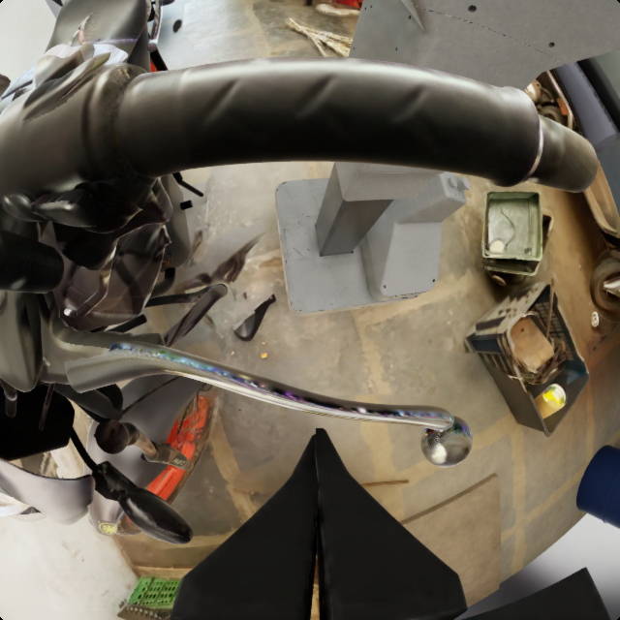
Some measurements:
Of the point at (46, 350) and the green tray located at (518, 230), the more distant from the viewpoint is the green tray located at (518, 230).
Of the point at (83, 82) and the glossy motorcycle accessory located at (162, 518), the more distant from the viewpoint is the glossy motorcycle accessory located at (162, 518).
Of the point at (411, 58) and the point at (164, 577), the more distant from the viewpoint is the point at (164, 577).
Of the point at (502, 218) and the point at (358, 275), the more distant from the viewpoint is the point at (502, 218).
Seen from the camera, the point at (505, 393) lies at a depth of 125.9 centimeters.
